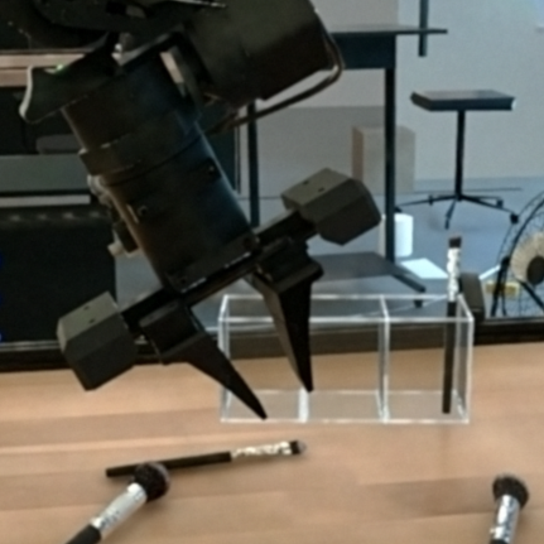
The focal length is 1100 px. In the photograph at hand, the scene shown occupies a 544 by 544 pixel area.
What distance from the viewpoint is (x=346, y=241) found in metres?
0.568

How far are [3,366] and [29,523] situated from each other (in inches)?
10.34

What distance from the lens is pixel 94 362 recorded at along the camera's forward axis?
547mm

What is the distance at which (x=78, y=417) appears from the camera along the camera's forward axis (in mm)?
805

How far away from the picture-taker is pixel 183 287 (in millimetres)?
553

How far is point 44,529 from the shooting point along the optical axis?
64.2 centimetres

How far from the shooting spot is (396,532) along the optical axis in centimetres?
63.7

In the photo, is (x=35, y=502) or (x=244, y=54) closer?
(x=244, y=54)

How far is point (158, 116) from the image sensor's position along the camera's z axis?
533 millimetres

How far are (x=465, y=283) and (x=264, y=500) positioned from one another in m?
0.371

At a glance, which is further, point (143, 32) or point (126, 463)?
point (126, 463)

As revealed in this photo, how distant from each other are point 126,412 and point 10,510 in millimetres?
162

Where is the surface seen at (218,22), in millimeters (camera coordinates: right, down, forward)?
(-26, -122, 536)

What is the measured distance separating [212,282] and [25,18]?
16.1 centimetres

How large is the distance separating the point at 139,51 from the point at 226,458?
0.294m

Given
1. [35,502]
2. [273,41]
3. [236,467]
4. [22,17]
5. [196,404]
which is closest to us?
[22,17]

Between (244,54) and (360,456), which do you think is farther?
(360,456)

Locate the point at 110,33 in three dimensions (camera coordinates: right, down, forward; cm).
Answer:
(-8.1, -12.0, 54.9)

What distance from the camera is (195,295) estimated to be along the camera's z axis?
56.6cm

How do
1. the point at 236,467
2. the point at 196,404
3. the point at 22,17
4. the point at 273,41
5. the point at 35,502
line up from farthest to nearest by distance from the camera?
the point at 196,404, the point at 236,467, the point at 35,502, the point at 273,41, the point at 22,17

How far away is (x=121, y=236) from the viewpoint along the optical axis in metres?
0.618

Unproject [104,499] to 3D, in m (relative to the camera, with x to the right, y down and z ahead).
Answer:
(-0.104, 0.141, 0.679)

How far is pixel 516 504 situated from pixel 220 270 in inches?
8.85
